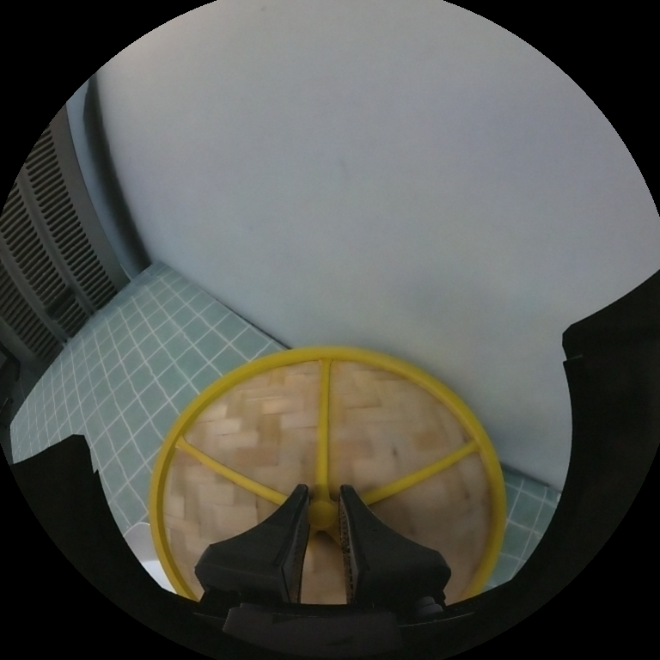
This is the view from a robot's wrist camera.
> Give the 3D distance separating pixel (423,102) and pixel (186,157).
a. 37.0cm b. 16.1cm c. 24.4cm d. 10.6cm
c.
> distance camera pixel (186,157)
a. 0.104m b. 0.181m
b.
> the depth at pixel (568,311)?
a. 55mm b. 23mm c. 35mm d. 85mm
d.
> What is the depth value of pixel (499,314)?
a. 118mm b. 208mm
a.
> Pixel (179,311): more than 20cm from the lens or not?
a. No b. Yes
b.
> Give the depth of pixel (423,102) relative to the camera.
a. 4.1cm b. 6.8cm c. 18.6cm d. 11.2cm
b.
